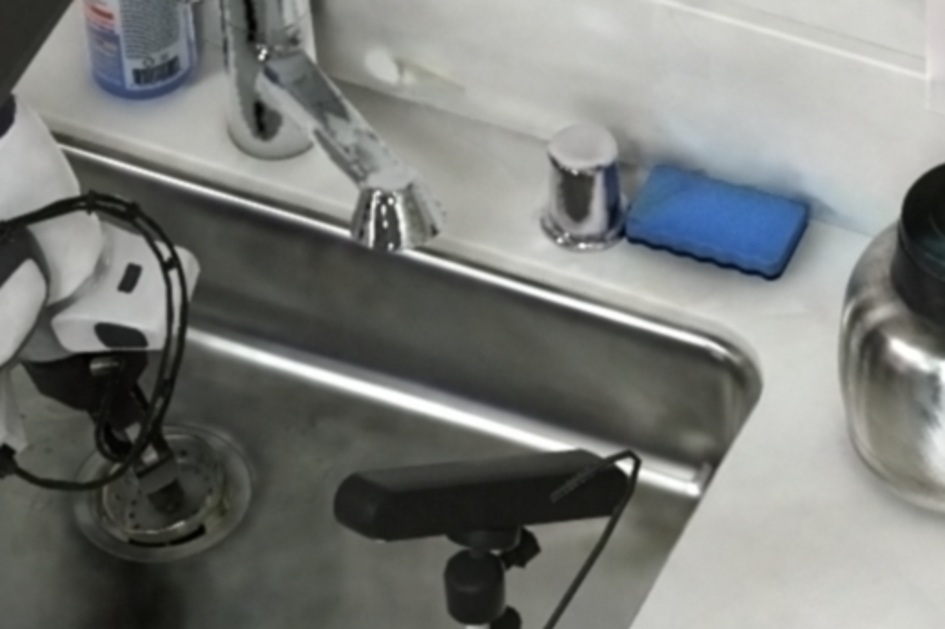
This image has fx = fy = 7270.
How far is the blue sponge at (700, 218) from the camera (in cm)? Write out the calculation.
Real span ≈ 10.3 cm
Opposite edges: (635, 201), (797, 244)
Span in pixels = sqrt((797 - 635)^2 + (244 - 201)^2) = 168 px
Depth = focal length * real span / span in pixels = 7270 * 10.3 / 168 = 445.7 cm
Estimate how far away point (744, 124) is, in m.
4.38
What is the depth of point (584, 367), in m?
4.43
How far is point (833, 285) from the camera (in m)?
4.38
